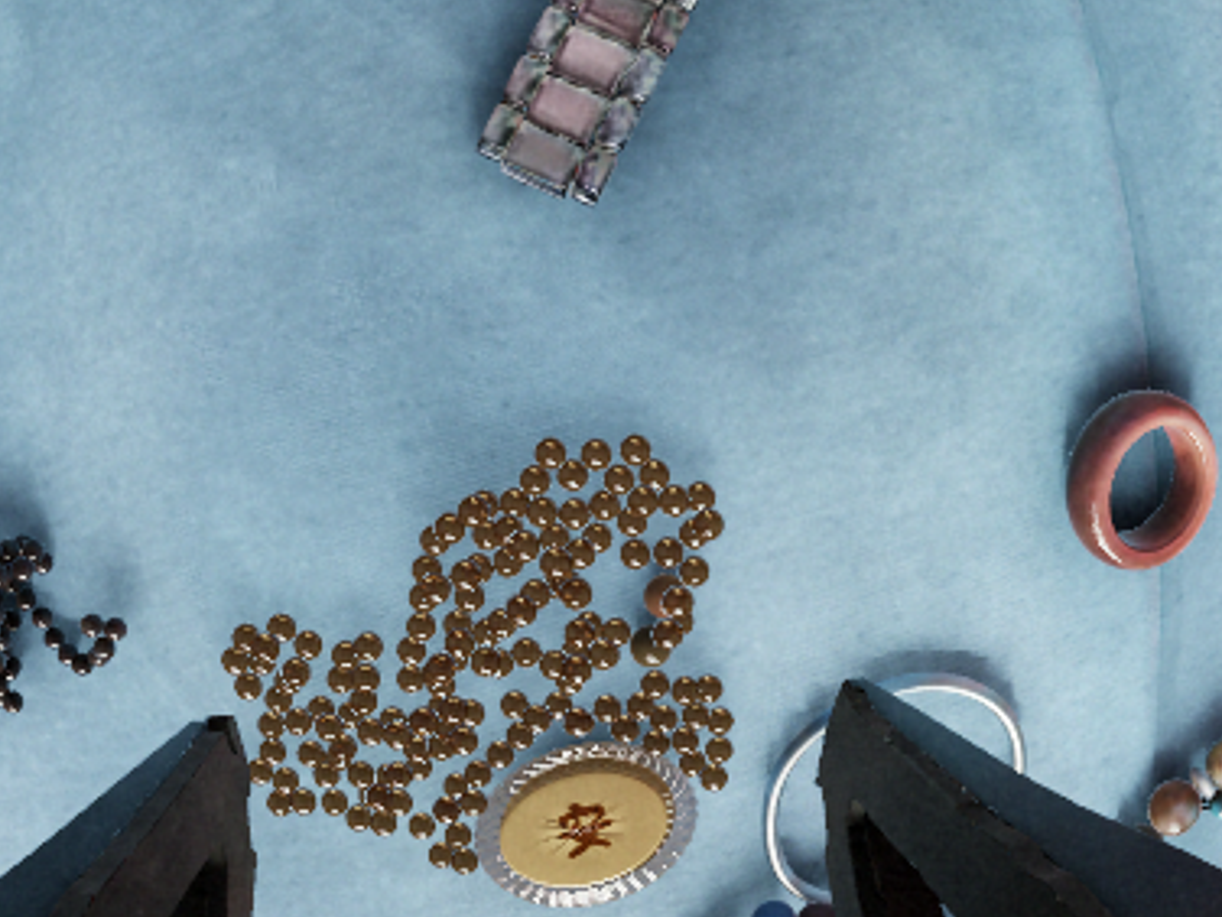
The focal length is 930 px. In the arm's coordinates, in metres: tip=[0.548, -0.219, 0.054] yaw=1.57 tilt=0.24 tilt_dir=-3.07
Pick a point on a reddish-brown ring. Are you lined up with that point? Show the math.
Reddish-brown ring: pixel (1187, 437)
Spot straight below the gripper: (528, 618)
Offset right in the picture: about 0.106 m
Offset up in the picture: about 0.025 m
Picture right, in the arm's axes = (cos(yaw), sin(yaw)) = (cos(1.57), sin(1.57)) = (0.001, 1.000)
Picture up, in the arm's axes = (-sin(yaw), cos(yaw)) = (-1.000, 0.001)
Move = offset right * picture right + offset up * picture up = 0.106 * (0.001, 1.000) + 0.025 * (-1.000, 0.001) = (-0.025, 0.106) m
Target = tip + move = (0.548, -0.219) + (-0.025, 0.106) = (0.523, -0.113) m
Distance to move = sqrt((-0.025)^2 + 0.106^2) = 0.109 m
Lined up (within 0.02 m)? 0.109 >= 0.02, so no
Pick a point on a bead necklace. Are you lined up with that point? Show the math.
Bead necklace: pixel (576, 795)
Spot straight below the gripper: (528, 618)
Offset right in the picture: about 0.006 m
Offset up in the picture: about -0.028 m
Picture right, in the arm's axes = (cos(yaw), sin(yaw)) = (cos(1.57), sin(1.57)) = (0.001, 1.000)
Picture up, in the arm's axes = (-sin(yaw), cos(yaw)) = (-1.000, 0.001)
Move = offset right * picture right + offset up * picture up = 0.006 * (0.001, 1.000) + (-0.028) * (-1.000, 0.001) = (0.028, 0.006) m
Target = tip + move = (0.548, -0.219) + (0.028, 0.006) = (0.576, -0.213) m
Distance to move = sqrt(0.028^2 + 0.006^2) = 0.029 m
Lined up (within 0.02 m)? 0.029 >= 0.02, so no
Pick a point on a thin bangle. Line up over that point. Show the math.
Thin bangle: pixel (781, 873)
Spot straight below the gripper: (528, 618)
Offset right in the picture: about 0.042 m
Offset up in the picture: about -0.051 m
Picture right, in the arm's axes = (cos(yaw), sin(yaw)) = (cos(1.57), sin(1.57)) = (0.001, 1.000)
Picture up, in the arm's axes = (-sin(yaw), cos(yaw)) = (-1.000, 0.001)
Move = offset right * picture right + offset up * picture up = 0.042 * (0.001, 1.000) + (-0.051) * (-1.000, 0.001) = (0.051, 0.042) m
Target = tip + move = (0.548, -0.219) + (0.051, 0.042) = (0.599, -0.177) m
Distance to move = sqrt(0.051^2 + 0.042^2) = 0.066 m
Lined up to begin with (within 0.02 m)? 0.066 >= 0.02, so no
